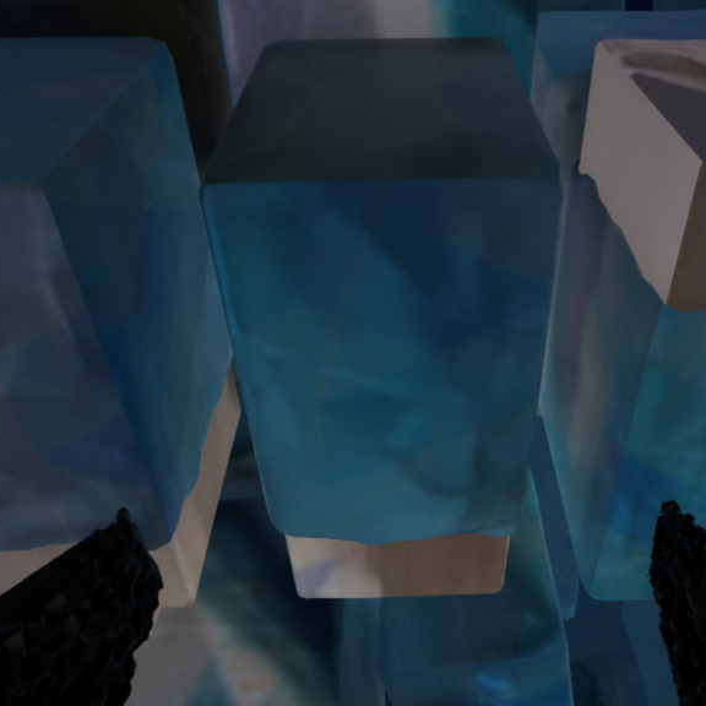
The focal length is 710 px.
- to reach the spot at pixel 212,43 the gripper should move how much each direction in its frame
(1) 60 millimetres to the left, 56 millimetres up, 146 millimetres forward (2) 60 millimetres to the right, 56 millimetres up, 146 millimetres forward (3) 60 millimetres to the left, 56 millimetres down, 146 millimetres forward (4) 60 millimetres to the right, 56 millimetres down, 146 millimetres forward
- (1)
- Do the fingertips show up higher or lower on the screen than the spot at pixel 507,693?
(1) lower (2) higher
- (2)
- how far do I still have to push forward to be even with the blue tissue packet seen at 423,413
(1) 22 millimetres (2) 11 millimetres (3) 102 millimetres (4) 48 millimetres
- (4)
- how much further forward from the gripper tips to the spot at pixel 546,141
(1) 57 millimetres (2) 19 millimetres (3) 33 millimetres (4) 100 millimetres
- (1)
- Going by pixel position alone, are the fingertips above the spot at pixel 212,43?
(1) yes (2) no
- (2)
